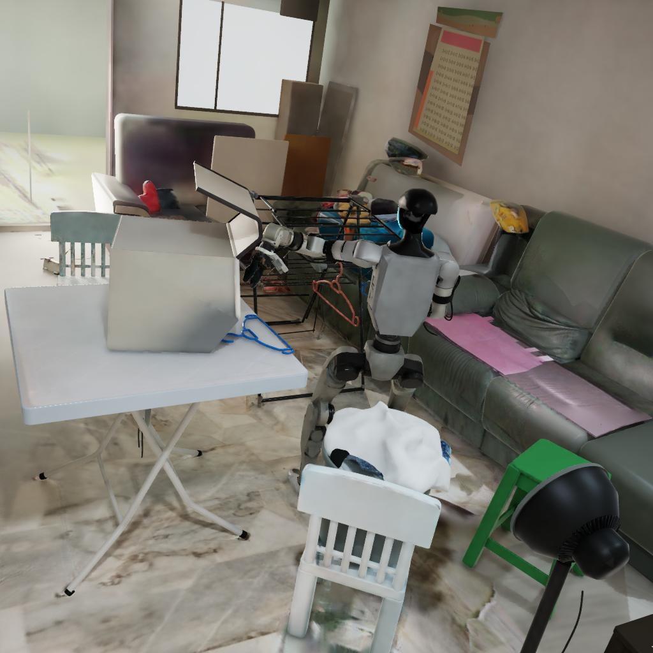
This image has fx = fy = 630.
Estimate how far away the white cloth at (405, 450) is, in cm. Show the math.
Actual size ≈ 36.0 cm
Opposite edges: (333, 419), (450, 470)
Apparent size = √((450 - 333)² + (470 - 419)²) = 128 px
Depth = focal length × actual size / apparent size = 630 × 36.0 / 128 = 177.2 cm
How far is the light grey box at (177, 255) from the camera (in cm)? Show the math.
Actual size ≈ 34.7 cm
Opposite edges: (109, 253), (239, 258)
Apparent size = √((239 - 109)² + (258 - 253)²) = 130 px
Depth = focal length × actual size / apparent size = 630 × 34.7 / 130 = 168.2 cm
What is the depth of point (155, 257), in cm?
172.8
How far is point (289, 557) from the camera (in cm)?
219.5
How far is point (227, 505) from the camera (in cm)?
238.7
